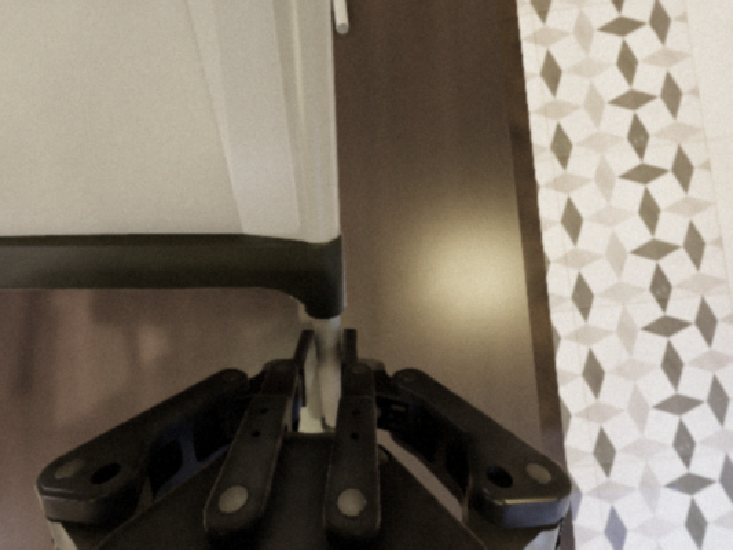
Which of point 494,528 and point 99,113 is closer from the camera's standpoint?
point 494,528

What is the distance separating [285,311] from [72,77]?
168mm

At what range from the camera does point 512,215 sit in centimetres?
23.6

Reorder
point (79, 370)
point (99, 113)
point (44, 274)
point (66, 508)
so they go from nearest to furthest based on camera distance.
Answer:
point (66, 508), point (99, 113), point (44, 274), point (79, 370)

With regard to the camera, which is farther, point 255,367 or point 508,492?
point 255,367

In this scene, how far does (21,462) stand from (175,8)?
33.5cm

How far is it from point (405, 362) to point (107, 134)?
210 millimetres

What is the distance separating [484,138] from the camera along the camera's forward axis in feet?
0.779

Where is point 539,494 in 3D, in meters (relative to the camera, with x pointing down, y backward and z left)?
(0.050, -0.071, -0.039)

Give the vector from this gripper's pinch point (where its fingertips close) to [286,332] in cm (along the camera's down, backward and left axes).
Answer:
(0.5, -6.2, 4.1)

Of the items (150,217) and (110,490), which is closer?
(110,490)

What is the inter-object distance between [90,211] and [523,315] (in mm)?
262

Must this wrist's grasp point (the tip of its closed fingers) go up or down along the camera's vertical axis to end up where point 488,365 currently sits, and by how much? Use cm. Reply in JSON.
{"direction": "down", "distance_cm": 2.8}

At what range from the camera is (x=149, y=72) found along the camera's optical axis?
0.089 metres

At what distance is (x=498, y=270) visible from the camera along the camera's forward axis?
23.5 centimetres

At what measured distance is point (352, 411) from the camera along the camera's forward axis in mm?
90

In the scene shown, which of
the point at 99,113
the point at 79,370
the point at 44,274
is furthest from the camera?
the point at 79,370

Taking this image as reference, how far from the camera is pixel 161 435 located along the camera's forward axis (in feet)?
0.285

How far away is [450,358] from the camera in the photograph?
0.759 ft

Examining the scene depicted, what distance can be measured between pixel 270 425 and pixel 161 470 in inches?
1.80

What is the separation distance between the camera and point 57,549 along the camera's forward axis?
71 millimetres

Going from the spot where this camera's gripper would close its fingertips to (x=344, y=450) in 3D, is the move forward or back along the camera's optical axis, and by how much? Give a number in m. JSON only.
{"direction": "back", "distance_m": 0.089}

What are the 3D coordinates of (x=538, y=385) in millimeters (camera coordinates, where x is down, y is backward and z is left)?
(82, -233, -127)

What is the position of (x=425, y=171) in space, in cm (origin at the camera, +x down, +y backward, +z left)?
(-7.9, -23.5, -4.5)

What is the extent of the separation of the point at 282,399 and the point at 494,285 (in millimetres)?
189

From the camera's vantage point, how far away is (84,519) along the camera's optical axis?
66 mm

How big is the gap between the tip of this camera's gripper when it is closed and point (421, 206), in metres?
0.130
